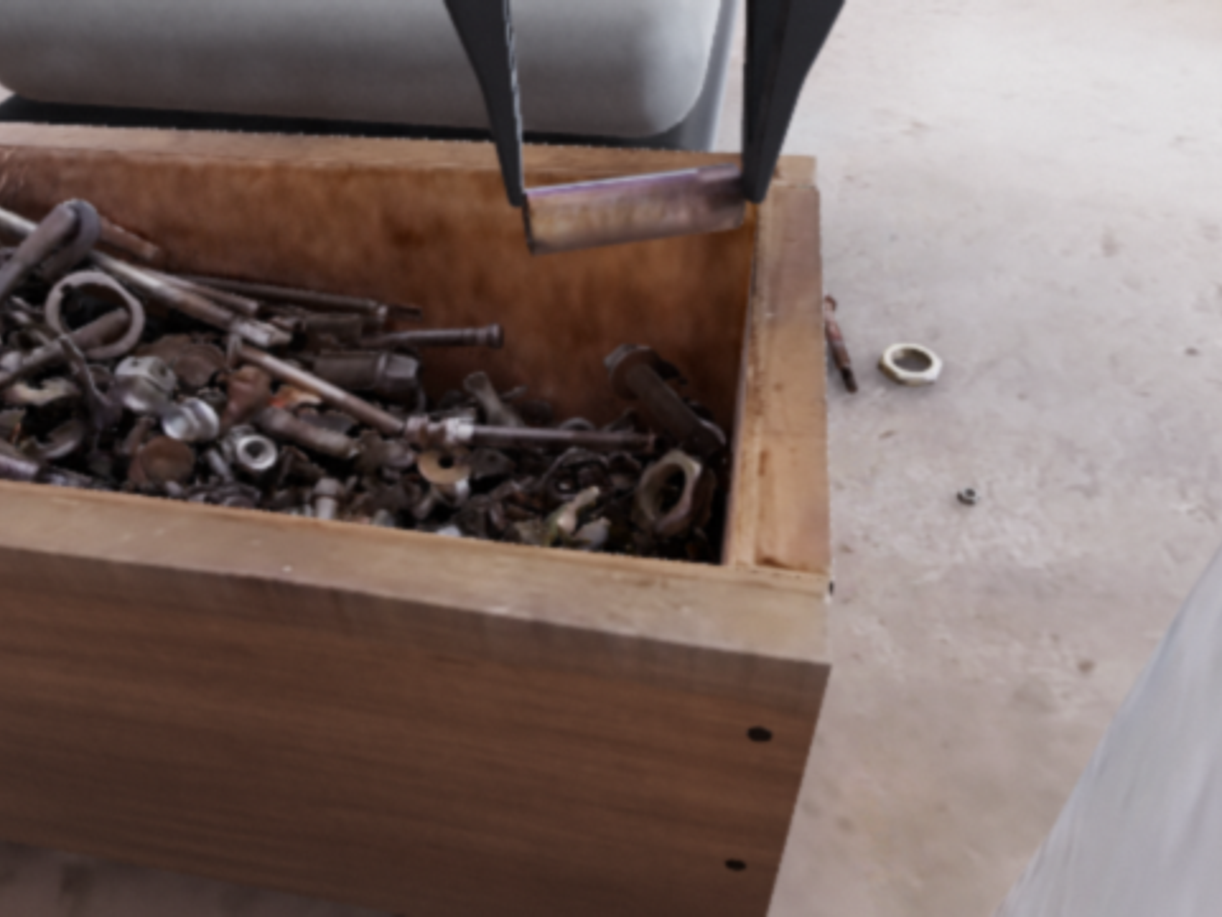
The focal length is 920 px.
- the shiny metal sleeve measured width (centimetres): 2
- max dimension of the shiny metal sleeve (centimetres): 6
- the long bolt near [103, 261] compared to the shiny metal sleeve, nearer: shiny metal sleeve
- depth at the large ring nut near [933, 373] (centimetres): 57
